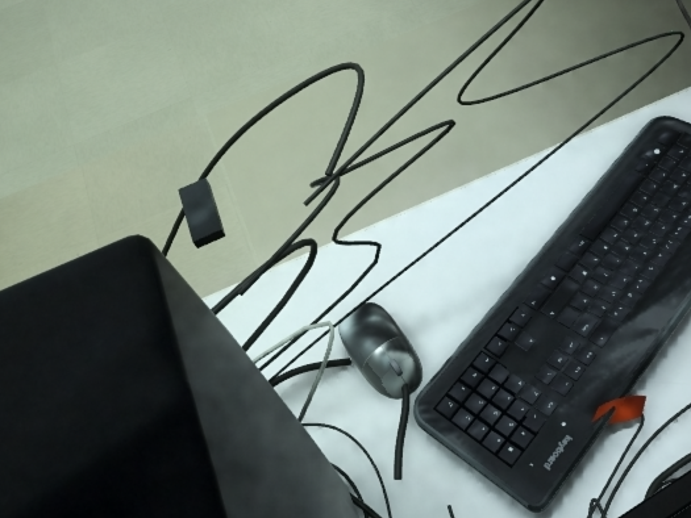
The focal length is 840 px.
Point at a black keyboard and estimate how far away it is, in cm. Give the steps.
Pixel: (596, 303)
Endpoints: (538, 251), (665, 341)
Size in the image = sqrt((665 - 538)**2 + (341 - 251)**2) = 156 px
True size ~ 15.9 cm
Distance = focal length * true size / size in the image = 840 * 15.9 / 156 = 85.6 cm
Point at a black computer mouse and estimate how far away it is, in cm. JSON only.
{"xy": [366, 342], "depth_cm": 83.7}
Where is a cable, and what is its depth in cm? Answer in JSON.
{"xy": [461, 58], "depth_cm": 48.9}
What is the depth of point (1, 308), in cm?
38.3
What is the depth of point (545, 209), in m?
0.939
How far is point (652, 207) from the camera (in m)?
0.894
